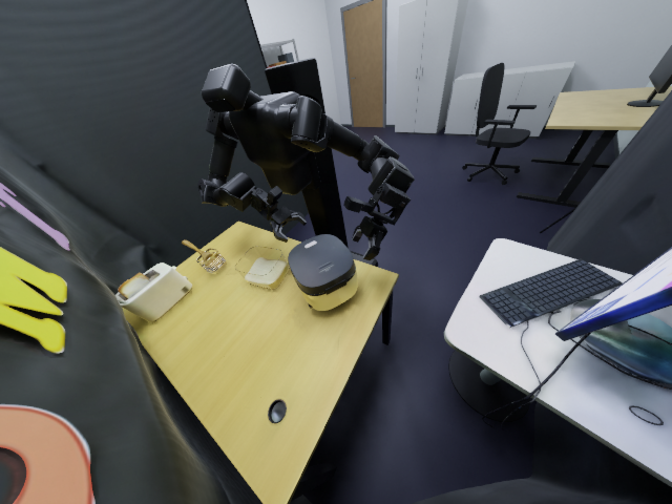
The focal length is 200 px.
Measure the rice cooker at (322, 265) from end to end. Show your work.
Physical size ≈ 30.2 cm
Opposite edges: (308, 238), (341, 303)
Size in pixels = √((341 − 308)² + (303 − 238)²) = 73 px
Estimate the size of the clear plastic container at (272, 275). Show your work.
Physical size ≈ 24.3 cm
Opposite edges: (238, 260), (287, 272)
Size in pixels = √((287 − 238)² + (272 − 260)²) = 50 px
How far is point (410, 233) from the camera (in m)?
2.107
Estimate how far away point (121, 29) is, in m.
1.043
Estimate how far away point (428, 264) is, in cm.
178.8
